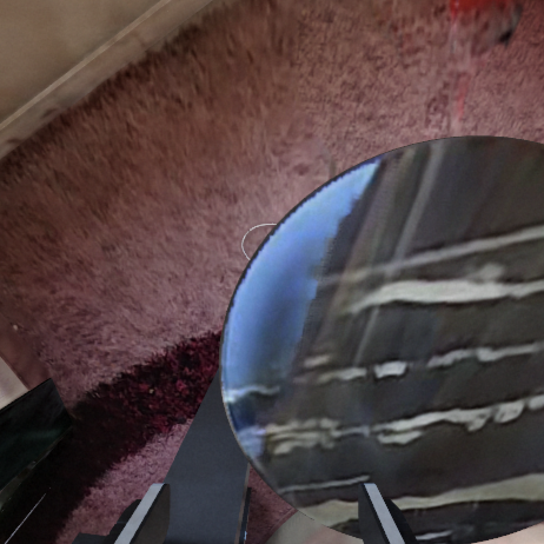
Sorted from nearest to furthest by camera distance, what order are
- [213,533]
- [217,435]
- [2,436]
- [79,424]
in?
[213,533] → [217,435] → [2,436] → [79,424]

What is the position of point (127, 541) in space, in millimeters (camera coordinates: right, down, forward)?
(-49, 92, 85)

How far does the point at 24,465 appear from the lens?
0.774m

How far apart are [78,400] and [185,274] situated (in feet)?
2.103

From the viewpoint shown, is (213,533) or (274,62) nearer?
(213,533)

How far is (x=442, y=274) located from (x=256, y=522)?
4.137 feet

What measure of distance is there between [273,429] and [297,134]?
703 millimetres

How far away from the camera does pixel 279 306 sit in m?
0.273

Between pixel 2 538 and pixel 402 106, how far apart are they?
7.312 ft

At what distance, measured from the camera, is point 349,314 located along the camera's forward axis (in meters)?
0.269

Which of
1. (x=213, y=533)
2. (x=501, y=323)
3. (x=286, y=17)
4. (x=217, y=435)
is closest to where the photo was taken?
(x=501, y=323)

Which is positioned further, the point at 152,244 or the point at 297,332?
the point at 152,244

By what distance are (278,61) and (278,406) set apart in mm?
806

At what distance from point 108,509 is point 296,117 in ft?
5.245

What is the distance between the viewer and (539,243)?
0.801ft

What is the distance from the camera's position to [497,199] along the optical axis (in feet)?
0.787

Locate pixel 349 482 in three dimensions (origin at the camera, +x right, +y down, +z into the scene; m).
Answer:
(0.097, 0.265, 0.308)

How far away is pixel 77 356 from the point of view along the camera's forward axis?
2.922ft

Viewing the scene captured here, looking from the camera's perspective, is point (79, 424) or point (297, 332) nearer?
point (297, 332)

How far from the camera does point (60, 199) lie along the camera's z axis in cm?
79.0

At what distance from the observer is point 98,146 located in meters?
0.753

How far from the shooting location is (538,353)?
10.37 inches

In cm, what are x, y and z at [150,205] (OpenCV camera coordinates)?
(-36.2, -19.5, 77.5)
